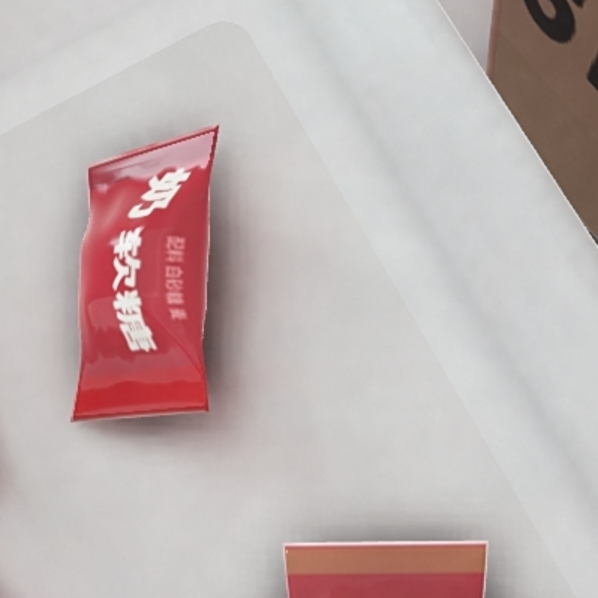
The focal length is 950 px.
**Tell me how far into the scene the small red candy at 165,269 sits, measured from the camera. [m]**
0.145 metres

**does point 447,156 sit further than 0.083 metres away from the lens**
yes

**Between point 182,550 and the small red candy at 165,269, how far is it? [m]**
0.045 metres

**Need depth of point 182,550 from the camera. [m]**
0.150 metres

